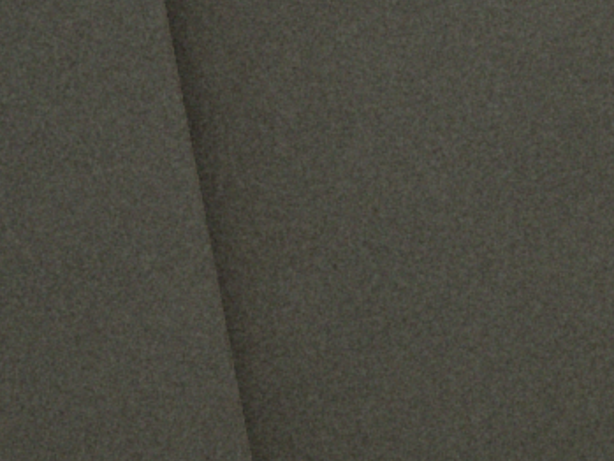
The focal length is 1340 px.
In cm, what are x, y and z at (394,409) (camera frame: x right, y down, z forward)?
(4.4, 9.0, 67.7)

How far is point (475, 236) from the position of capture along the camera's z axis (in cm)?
58.3

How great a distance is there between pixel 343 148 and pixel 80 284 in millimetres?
112

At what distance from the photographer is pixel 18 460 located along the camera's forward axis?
23.44 inches

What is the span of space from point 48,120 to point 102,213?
5.2 centimetres

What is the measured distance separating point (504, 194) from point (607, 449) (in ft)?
0.885

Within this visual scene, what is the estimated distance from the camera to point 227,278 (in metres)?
0.563

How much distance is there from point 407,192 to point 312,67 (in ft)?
0.289

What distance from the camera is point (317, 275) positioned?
576mm

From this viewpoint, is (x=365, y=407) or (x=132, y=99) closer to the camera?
(x=132, y=99)

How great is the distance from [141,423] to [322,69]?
0.198 m

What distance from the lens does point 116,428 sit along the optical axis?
23.44 inches

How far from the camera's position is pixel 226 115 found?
1.608ft

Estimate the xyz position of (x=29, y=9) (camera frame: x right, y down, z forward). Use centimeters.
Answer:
(-8.3, -6.6, 41.1)

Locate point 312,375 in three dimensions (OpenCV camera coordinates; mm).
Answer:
(3, 68, 635)

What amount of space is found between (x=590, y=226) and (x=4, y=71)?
0.283 metres

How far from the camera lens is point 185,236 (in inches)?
20.00

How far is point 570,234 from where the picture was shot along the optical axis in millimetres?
599

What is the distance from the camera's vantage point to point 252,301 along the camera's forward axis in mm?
579
